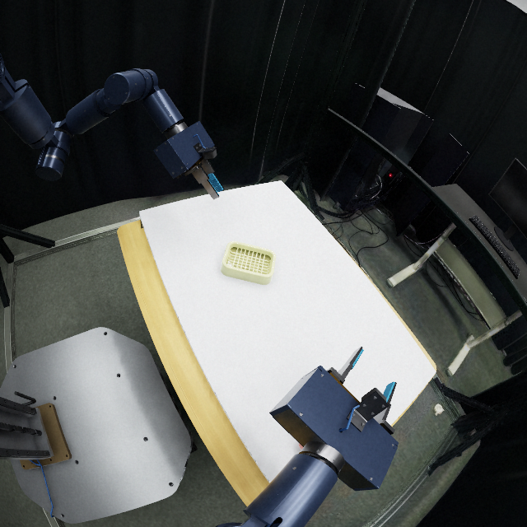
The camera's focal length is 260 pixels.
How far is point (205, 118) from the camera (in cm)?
142.0
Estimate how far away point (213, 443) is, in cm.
39.1
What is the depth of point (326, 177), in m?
1.92
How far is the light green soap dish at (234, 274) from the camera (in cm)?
59.4
